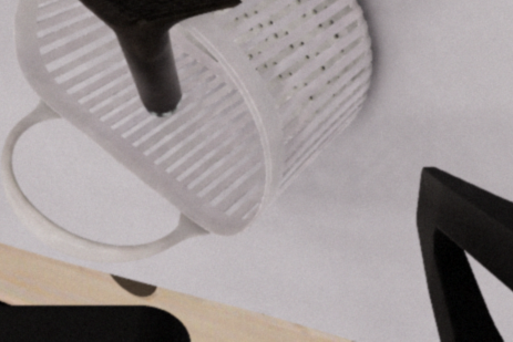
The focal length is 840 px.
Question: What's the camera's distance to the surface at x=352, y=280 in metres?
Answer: 0.442

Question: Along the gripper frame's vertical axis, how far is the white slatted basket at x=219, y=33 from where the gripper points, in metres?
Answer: down 0.017

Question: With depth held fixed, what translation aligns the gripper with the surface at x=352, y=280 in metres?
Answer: right 0.071 / down 0.188

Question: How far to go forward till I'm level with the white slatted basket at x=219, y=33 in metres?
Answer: 0.128

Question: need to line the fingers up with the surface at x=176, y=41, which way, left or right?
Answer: left

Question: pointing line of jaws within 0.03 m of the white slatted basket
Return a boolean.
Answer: True

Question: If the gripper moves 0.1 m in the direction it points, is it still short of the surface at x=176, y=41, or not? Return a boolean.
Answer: True

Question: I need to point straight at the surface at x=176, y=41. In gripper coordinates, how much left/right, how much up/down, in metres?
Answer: left 0.022 / down 0.072

